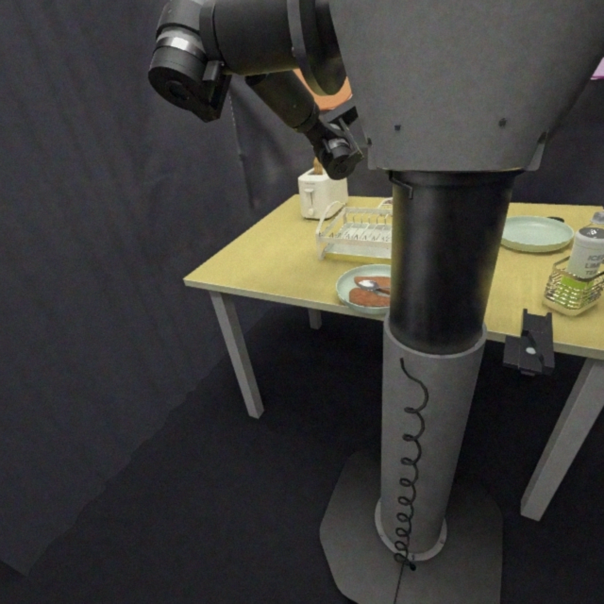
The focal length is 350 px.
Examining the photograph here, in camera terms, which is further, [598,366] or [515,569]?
[515,569]

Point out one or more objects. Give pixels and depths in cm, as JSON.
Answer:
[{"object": "wire utensil basket", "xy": [549, 301], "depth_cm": 77.2}, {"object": "white dish rack", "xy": [380, 243], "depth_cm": 97.6}, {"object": "light green plate", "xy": [544, 240], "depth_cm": 102.2}]

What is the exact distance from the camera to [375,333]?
6.233ft

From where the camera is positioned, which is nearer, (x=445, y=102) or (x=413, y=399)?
(x=445, y=102)

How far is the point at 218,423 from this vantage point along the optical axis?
1.543 meters

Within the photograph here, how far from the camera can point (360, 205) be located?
4.734ft

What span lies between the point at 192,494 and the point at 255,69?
53.19 inches

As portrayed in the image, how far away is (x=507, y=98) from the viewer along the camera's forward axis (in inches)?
13.45

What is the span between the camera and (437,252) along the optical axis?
1.594ft

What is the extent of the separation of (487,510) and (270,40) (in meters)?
1.335

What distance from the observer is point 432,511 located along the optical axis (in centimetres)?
88.0

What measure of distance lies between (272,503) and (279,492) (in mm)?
45

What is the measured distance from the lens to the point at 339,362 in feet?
5.753

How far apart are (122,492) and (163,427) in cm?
28.5

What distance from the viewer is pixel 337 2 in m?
0.373

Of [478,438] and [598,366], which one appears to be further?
[478,438]

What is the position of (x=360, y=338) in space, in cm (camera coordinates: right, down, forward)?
(31.6, 19.4, 188.3)

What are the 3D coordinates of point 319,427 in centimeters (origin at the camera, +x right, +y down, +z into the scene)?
(7.3, 52.1, 146.5)
